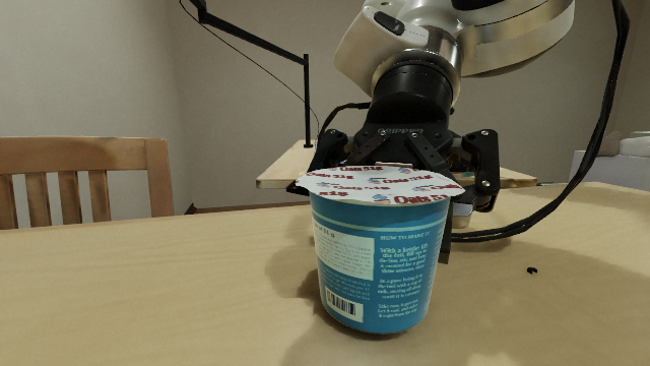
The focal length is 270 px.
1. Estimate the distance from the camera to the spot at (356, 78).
~284 millimetres.
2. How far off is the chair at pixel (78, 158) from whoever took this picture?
~482 millimetres.
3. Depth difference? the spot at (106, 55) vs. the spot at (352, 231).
~1155 millimetres.
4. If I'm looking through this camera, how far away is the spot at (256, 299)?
~194 millimetres.
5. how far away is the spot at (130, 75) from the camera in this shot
~1534 millimetres.
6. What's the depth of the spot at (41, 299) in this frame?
~197 millimetres.
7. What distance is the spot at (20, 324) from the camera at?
~173 millimetres.
